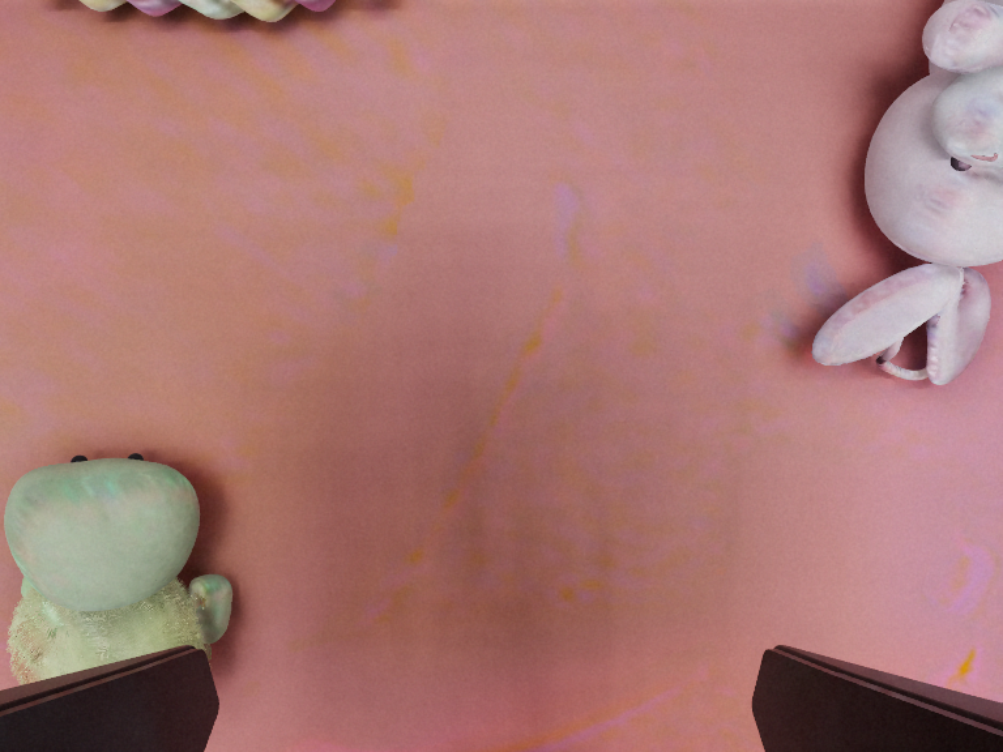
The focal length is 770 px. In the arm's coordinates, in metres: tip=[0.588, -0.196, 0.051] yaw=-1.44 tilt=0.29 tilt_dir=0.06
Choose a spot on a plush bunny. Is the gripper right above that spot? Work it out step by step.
Plush bunny: at (923, 158)
Where the gripper would land: (485, 455)
Offset right in the image ≈ 0.083 m
Offset up in the image ≈ 0.067 m
Image right, in the arm's axes = (cos(yaw), sin(yaw)) = (cos(-1.44), sin(-1.44)) = (0.130, -0.991)
Image up, in the arm's axes = (-sin(yaw), cos(yaw)) = (0.991, 0.130)
Move = offset right × image right + offset up × image up = 0.083 × (0.130, -0.991) + 0.067 × (0.991, 0.130) = (0.077, -0.074) m
Goal = tip + move = (0.588, -0.196) + (0.077, -0.074) = (0.665, -0.270) m
Distance to move = √(0.077² + (-0.074)²) = 0.107 m
Lined up (within 0.02 m)? 0.107 ≥ 0.02, so no
